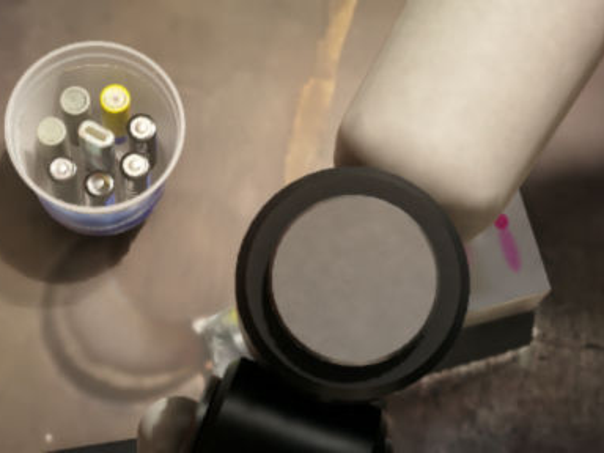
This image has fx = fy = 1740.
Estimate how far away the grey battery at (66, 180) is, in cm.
84.0
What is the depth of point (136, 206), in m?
0.804
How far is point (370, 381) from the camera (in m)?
0.465
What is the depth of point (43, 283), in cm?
84.1
